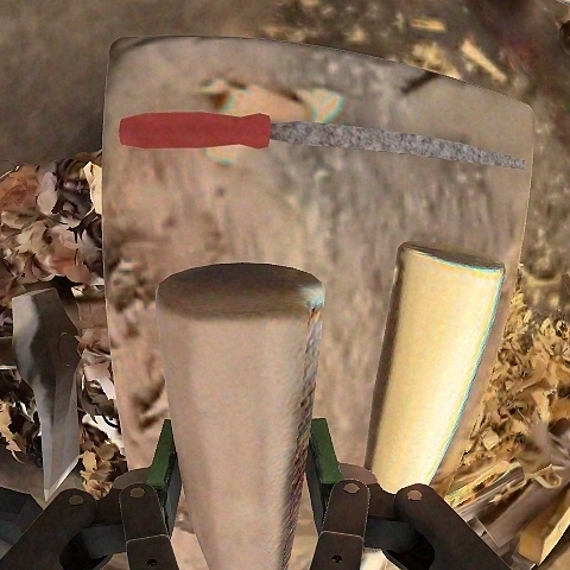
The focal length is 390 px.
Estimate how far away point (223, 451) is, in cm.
10.9
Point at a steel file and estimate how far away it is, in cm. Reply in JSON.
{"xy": [223, 134], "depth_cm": 14.8}
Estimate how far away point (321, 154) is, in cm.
16.7
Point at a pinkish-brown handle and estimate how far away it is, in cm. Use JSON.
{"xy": [257, 393], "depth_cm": 10.2}
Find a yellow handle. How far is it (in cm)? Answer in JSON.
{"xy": [438, 317], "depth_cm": 14.3}
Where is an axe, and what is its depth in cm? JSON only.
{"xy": [39, 336], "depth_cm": 25.7}
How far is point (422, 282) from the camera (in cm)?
14.5
